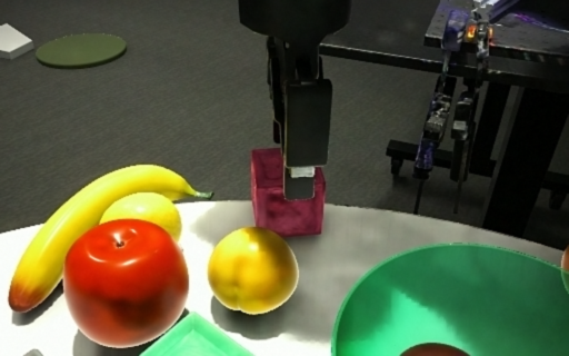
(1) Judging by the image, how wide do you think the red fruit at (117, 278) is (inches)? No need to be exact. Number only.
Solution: 3
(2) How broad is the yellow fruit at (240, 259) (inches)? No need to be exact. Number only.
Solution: 2
